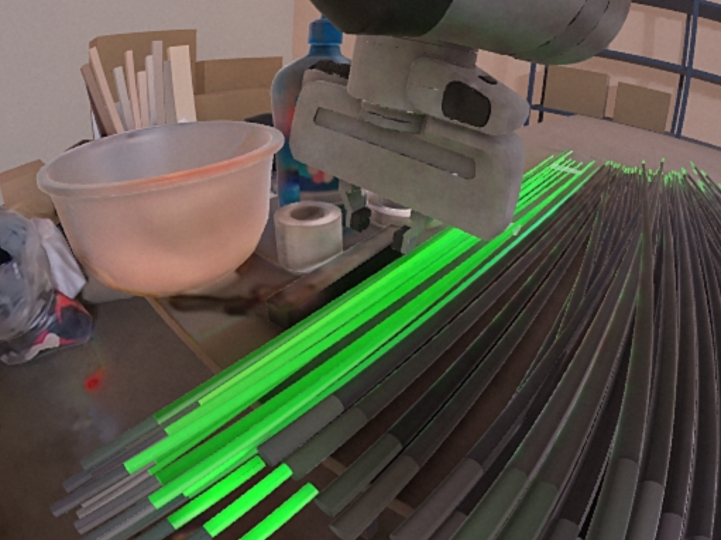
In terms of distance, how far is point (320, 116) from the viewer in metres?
0.294

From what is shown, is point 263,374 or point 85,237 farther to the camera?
point 85,237

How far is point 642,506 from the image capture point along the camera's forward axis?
0.084 m

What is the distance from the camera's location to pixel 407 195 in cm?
27.4

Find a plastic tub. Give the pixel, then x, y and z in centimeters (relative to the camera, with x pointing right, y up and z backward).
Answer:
(175,212), at (-13.2, 3.7, -24.9)

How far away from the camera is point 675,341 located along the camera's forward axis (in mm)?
156

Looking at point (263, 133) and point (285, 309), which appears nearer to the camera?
point (285, 309)

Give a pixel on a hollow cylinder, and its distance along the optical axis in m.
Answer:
(315, 231), 0.328 m

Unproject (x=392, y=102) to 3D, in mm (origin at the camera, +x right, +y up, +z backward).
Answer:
(18, 104, -223)

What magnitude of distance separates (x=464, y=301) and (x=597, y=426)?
15.9 centimetres

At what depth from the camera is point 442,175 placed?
0.824 ft

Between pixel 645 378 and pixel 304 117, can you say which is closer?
pixel 645 378

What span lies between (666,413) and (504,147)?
17.5 centimetres

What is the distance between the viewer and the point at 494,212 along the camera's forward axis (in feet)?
0.777

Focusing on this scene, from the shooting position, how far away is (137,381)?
1241mm

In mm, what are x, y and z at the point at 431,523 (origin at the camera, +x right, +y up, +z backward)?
(24, -105, -133)

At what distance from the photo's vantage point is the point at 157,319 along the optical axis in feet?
5.121

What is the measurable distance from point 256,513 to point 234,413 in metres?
0.897

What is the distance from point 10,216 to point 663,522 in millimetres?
1880
